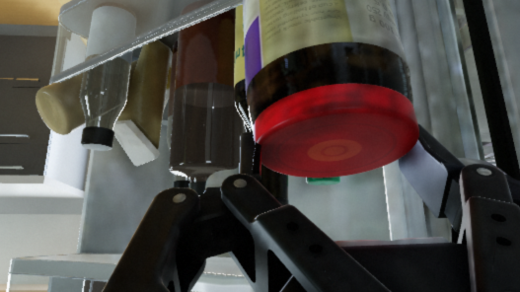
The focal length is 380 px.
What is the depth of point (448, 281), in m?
0.084
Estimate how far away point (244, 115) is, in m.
0.328
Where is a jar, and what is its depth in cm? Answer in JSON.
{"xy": [344, 33], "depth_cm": 13.8}
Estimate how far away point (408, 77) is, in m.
0.145
